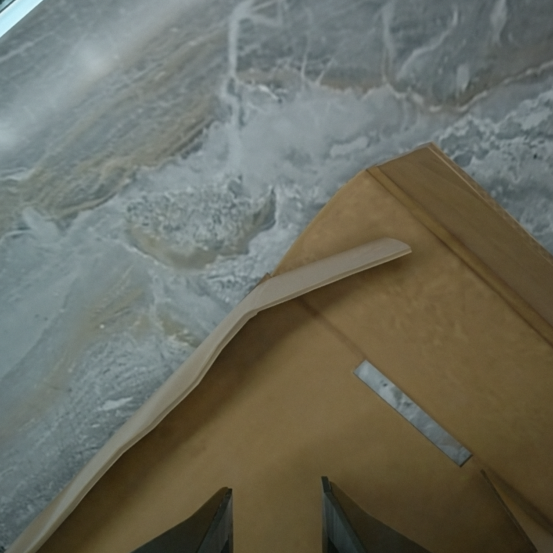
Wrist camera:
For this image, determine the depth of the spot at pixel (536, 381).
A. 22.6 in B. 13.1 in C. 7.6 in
C.
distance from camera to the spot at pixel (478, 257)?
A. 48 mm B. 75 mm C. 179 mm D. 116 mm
C.
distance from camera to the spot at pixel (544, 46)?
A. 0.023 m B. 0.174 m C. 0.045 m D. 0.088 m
B.
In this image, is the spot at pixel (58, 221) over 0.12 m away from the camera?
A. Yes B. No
A.
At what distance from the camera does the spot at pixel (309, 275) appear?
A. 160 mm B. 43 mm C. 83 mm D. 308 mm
A.
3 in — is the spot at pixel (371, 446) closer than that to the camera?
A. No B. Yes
A.
